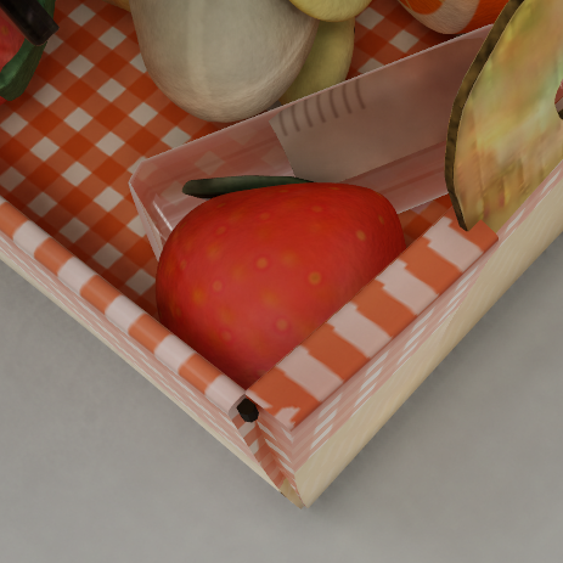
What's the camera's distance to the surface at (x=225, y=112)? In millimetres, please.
407mm
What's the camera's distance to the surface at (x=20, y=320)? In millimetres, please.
423mm
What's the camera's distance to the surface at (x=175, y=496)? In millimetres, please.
397mm
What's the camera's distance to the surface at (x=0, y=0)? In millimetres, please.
376mm
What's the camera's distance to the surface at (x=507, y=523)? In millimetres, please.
387mm
